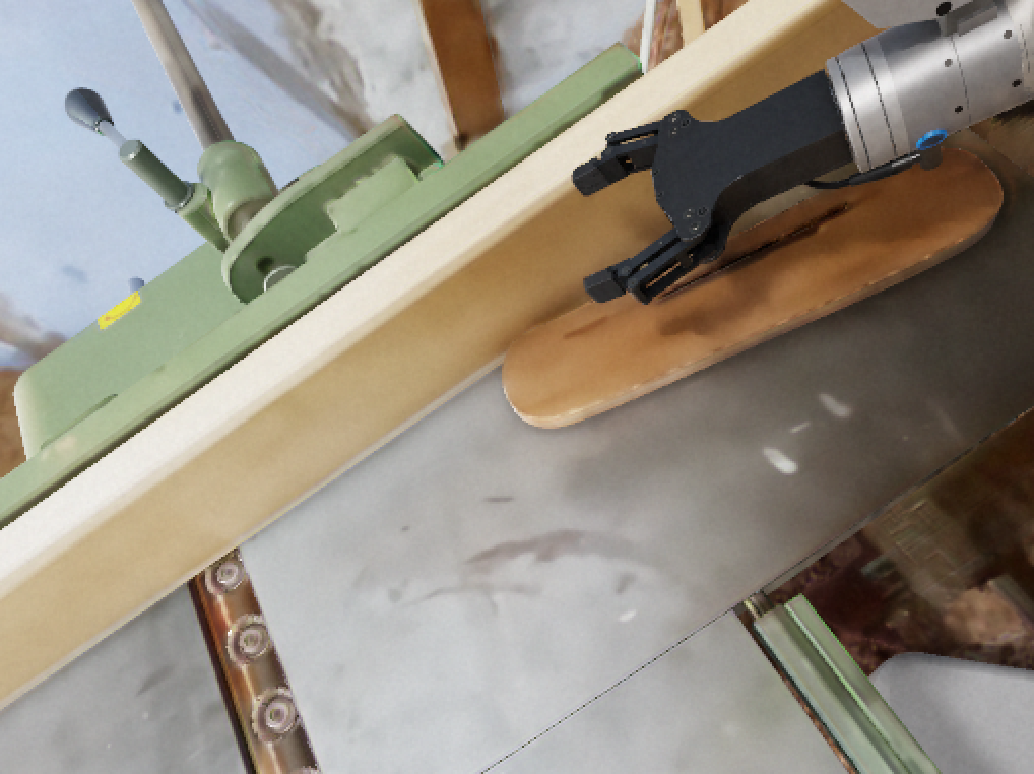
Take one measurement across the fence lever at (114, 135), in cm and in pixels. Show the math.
Physical span ≈ 13.4 cm
Edge pixels: (69, 92), (186, 204)
Span in pixels = sqrt((186 - 69)^2 + (204 - 92)^2) = 162 px
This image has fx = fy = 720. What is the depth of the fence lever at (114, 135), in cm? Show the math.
Distance from the camera = focal length * physical span / span in pixels = 720 * 13.4 / 162 = 59.6 cm
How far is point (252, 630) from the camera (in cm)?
58.8
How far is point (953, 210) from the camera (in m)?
0.513
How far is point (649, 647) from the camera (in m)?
0.486
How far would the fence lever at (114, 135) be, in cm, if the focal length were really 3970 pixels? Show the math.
Distance from the camera = focal length * physical span / span in pixels = 3970 * 13.4 / 162 = 328.4 cm
